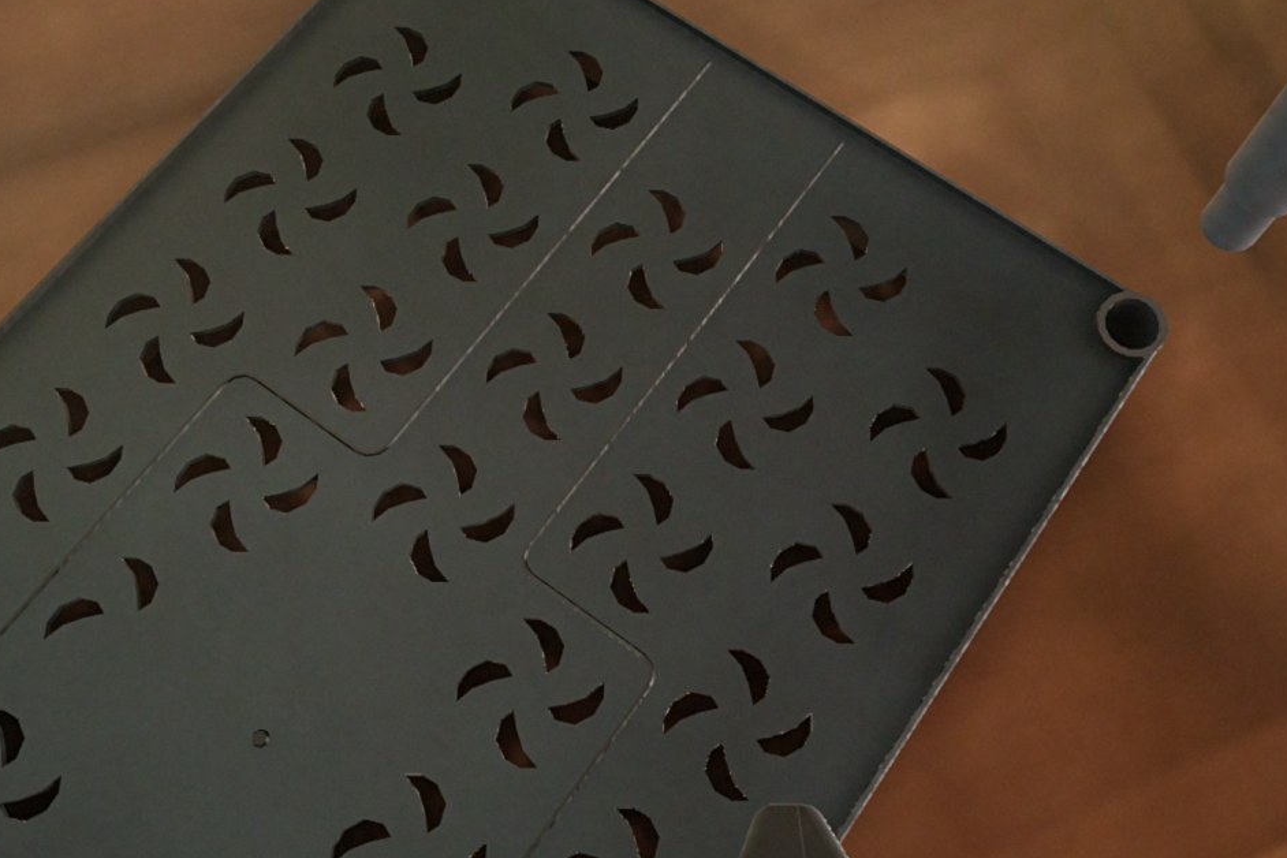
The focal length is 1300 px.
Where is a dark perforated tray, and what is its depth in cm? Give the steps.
Location: (247, 775)
Endpoints: (25, 296), (848, 829)
Apparent size = √((848 - 25)² + (829 - 296)²) = 981 px
True size ≈ 22.2 cm
Distance from the camera = focal length × true size / apparent size = 1300 × 22.2 / 981 = 29.4 cm
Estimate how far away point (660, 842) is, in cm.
26.7
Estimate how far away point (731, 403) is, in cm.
29.9
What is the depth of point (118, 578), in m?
0.282
